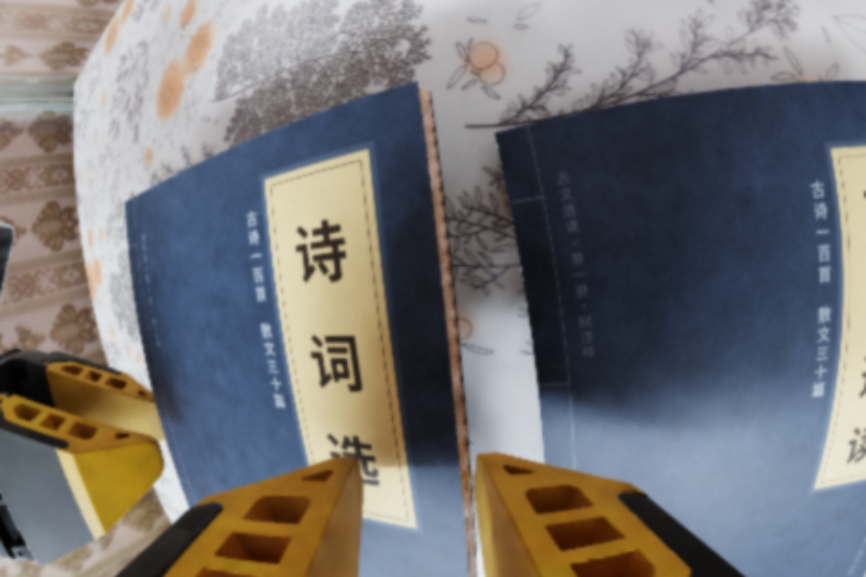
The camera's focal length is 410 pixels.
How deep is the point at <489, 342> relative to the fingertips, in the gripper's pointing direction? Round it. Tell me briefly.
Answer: Estimated 0.05 meters.
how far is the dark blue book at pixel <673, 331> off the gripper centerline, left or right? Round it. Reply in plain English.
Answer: Roughly 0.06 meters to the right for the dark blue book at pixel <673, 331>.
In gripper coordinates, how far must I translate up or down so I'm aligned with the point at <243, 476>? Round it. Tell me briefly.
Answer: Move the gripper 0.03 meters down.
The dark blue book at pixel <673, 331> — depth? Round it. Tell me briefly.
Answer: It's roughly 0.08 meters from the lens.
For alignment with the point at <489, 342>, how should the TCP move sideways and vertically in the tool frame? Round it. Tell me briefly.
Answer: Go 0.03 meters to the right and 0.01 meters up.
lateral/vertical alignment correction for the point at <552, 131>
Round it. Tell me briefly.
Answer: Shift 0.03 meters to the right and 0.08 meters up.
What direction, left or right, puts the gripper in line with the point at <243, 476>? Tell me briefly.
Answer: Left, judging by the image.
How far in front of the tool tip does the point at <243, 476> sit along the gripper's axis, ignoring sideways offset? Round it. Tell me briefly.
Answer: 0.02 meters forward.
